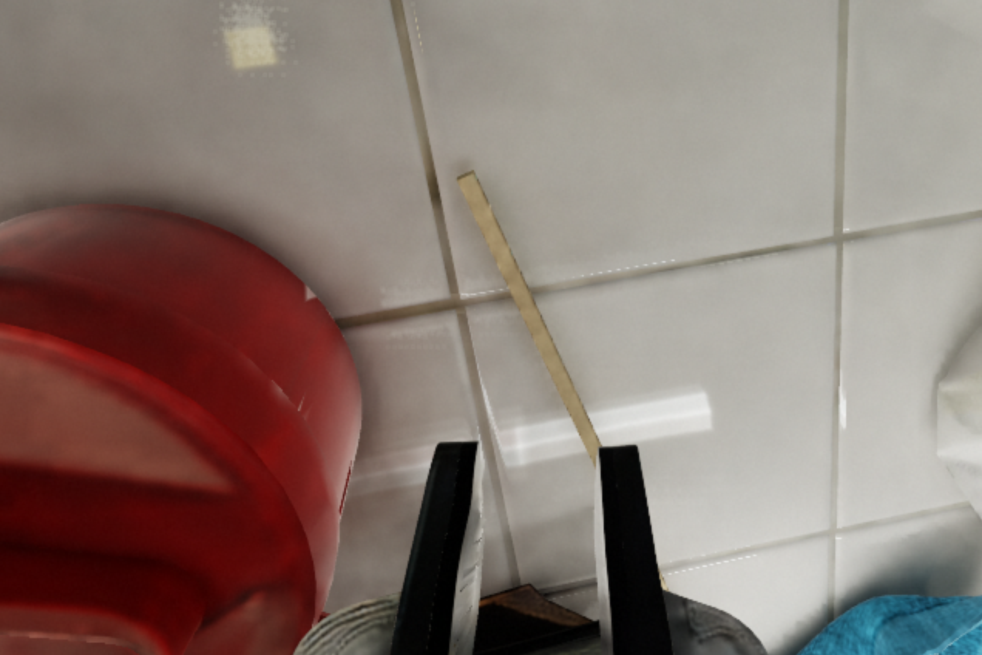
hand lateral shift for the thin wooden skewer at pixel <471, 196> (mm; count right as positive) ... -19
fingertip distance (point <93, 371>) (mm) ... 79
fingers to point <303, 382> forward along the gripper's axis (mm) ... 37
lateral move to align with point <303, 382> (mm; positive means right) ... -54
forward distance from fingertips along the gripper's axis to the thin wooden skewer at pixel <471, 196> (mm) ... 75
